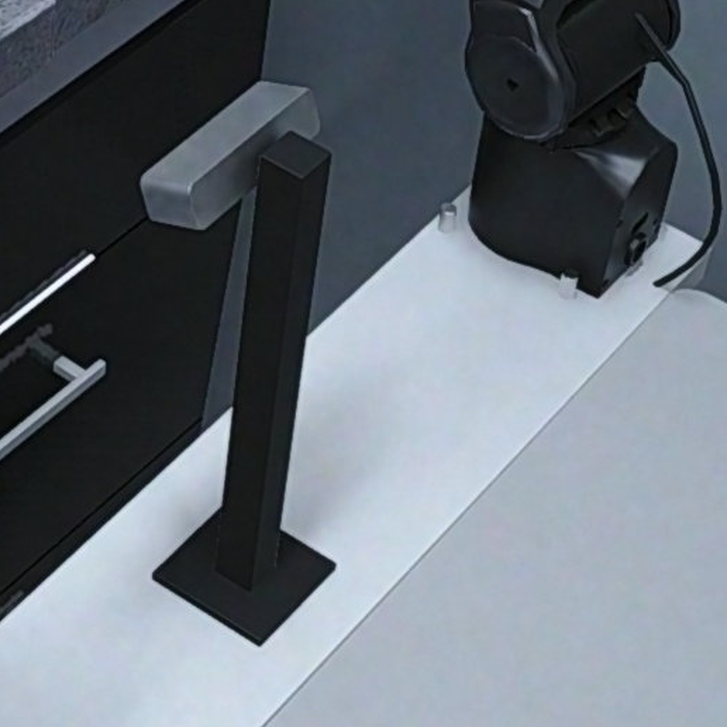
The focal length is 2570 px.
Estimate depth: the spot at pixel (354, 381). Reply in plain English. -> Approximately 122.3 cm.
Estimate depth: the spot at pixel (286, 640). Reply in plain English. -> Approximately 111.0 cm.
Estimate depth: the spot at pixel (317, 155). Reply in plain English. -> Approximately 95.9 cm.
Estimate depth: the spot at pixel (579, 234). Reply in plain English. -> Approximately 126.3 cm.
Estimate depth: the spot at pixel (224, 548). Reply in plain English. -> Approximately 111.2 cm.
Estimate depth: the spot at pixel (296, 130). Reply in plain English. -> Approximately 97.8 cm.
